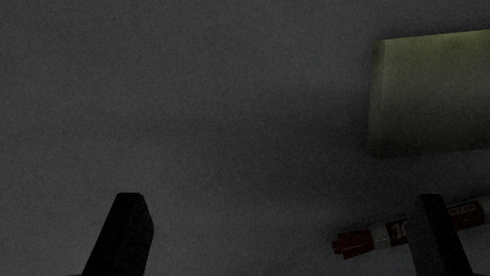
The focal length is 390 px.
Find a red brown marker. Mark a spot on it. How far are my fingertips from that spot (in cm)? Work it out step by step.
Where the fingertips would meet: pixel (279, 178), depth ≈ 13.7 cm
Red brown marker: pixel (473, 216), depth ≈ 25.9 cm
Forward = object depth - fingertip depth = 25.9 - 13.7 = 12.2 cm
Right of the fingertips ≈ 12.7 cm
Down from the fingertips ≈ 4.1 cm
Straight-line distance = √(forward² + right² + down²) = √(12.2² + 12.7² + 4.1²) = 18.1 cm
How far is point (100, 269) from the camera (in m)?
0.10
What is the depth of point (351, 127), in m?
0.24
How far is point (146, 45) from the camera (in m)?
0.20
